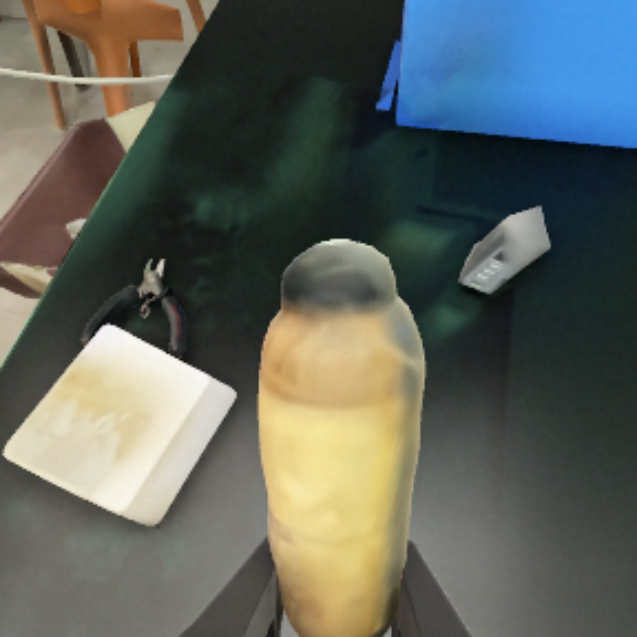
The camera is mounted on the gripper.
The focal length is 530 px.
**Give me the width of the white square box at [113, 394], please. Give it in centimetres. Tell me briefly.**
About 8.3 centimeters across.

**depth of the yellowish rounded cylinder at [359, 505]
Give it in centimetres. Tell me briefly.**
Estimated at 7.6 centimeters.

